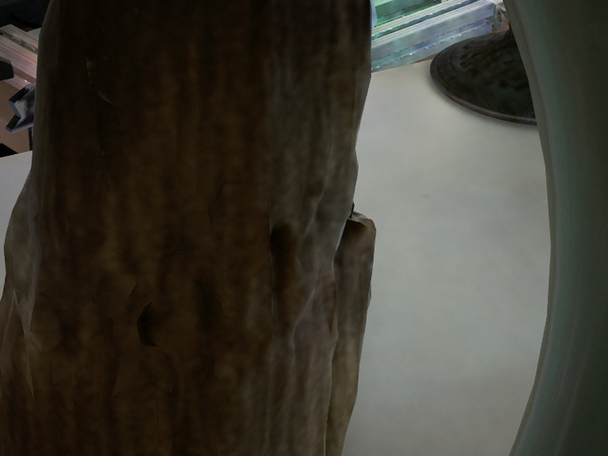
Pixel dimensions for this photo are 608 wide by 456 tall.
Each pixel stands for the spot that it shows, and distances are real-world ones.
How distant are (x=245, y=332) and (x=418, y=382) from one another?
0.14 meters

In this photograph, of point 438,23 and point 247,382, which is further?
point 438,23

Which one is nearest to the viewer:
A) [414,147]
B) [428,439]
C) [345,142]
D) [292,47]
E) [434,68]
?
[292,47]

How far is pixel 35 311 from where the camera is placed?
31.9cm

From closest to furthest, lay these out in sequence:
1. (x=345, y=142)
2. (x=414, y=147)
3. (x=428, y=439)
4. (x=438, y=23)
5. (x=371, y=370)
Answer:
(x=345, y=142) → (x=428, y=439) → (x=371, y=370) → (x=414, y=147) → (x=438, y=23)

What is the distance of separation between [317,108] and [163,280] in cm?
4.9

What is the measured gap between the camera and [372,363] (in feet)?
1.51

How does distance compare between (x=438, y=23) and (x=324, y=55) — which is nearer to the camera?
(x=324, y=55)

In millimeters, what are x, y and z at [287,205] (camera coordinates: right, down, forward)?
(-3, -5, 312)

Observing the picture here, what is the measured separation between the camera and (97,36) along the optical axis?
0.29 m

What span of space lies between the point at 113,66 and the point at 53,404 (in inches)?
3.23

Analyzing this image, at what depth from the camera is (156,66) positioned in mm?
291

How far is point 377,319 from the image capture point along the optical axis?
1.585ft

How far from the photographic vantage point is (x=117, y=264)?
0.31 meters

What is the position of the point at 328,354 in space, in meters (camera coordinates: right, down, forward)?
(0.006, 0.030, 0.350)

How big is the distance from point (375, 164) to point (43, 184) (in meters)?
0.28

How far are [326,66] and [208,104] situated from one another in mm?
29

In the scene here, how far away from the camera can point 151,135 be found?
29.8 centimetres

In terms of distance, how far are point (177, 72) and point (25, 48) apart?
3.802ft

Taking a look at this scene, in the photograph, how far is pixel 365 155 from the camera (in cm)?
58.4

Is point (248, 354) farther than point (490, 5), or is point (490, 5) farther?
point (490, 5)

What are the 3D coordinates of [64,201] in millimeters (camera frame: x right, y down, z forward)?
(-50, -6, 305)

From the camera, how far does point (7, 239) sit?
0.33m
